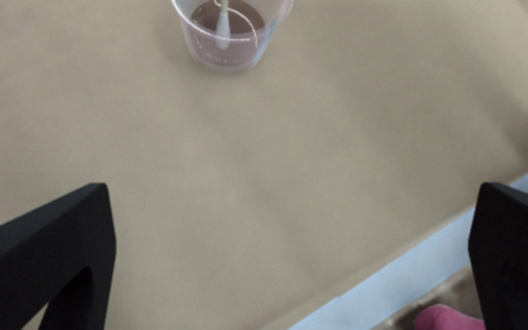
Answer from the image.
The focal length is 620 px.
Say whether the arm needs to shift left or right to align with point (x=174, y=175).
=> Left
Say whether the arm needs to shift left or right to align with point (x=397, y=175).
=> Right
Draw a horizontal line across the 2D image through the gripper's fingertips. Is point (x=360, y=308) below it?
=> Yep
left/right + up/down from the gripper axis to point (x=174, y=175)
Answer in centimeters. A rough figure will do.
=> 3 cm left; 4 cm down
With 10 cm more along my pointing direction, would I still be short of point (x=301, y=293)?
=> Nope
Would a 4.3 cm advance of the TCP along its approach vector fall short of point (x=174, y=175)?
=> Yep
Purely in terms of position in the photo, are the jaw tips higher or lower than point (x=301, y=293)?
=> Higher
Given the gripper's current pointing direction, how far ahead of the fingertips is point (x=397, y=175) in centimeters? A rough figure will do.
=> 9 cm
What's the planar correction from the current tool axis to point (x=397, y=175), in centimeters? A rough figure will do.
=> 4 cm right; 5 cm down
